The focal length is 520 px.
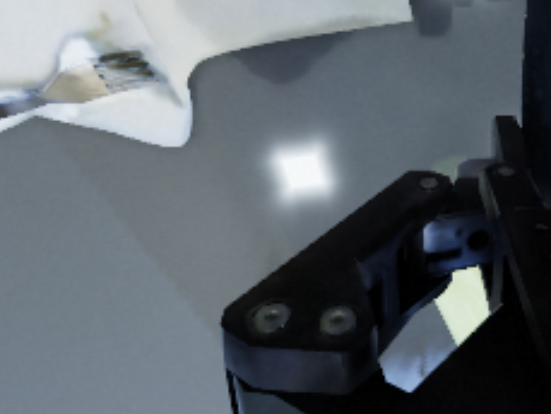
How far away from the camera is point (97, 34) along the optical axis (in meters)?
0.357

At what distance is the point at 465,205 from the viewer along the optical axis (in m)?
0.114

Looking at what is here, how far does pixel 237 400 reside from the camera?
3.82 inches

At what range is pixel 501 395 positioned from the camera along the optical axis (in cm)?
7.0

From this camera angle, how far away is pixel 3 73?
39.4 centimetres

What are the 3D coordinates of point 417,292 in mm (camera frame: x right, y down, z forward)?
(33, 19, 119)

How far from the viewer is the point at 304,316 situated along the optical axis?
0.086 meters

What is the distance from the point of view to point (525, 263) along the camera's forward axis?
0.080 meters

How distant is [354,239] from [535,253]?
33mm

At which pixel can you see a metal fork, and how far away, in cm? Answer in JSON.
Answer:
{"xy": [73, 85], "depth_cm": 37.9}

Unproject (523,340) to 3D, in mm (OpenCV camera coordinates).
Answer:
(38, 21, 77)

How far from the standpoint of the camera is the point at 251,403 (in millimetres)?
89
